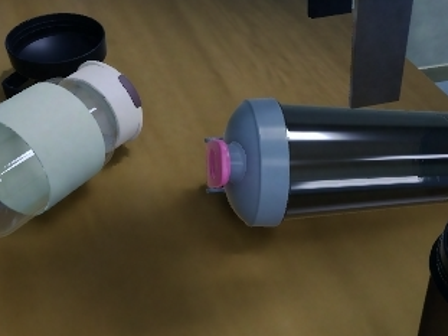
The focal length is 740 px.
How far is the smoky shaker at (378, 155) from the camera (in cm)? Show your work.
True size: about 7.4 cm
Edge pixels: (376, 109), (381, 210)
Size in pixels = sqrt((381 - 376)^2 + (210 - 109)^2) = 101 px
Depth = focal length * true size / size in pixels = 740 * 7.4 / 101 = 54.2 cm
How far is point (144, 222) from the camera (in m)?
0.562
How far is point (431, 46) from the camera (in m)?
1.907
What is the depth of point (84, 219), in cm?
56.0
